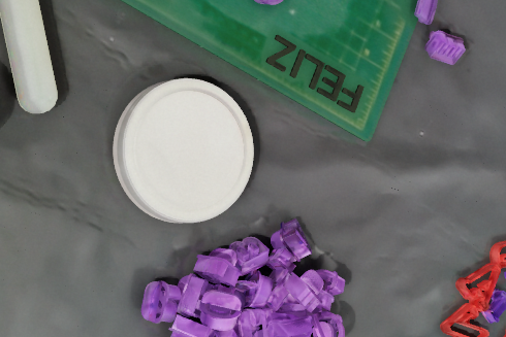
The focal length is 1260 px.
Question: Would a 20 centimeters slot accommodate the white round lid widthwise? Write 1 for yes and 0 for no.
Answer: 1

Question: What's the range from the camera to the white round lid (cm)?
Answer: 86.2

